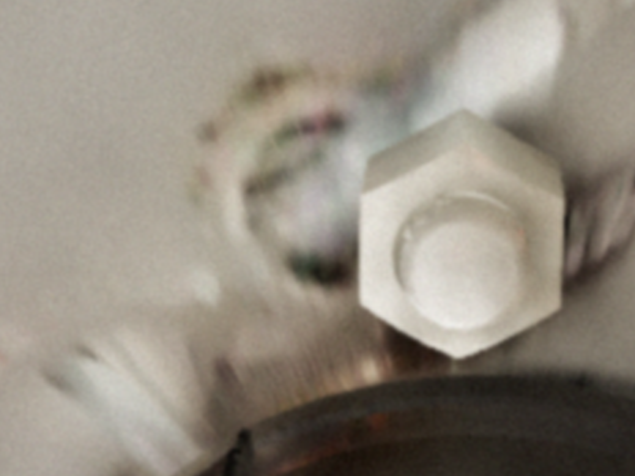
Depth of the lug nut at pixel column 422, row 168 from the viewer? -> 15.7 cm
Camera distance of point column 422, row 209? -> 15.9 cm
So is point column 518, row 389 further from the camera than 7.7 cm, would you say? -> Yes
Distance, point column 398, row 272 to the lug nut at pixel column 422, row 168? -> 1.1 cm
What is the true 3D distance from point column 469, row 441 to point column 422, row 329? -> 1.8 cm
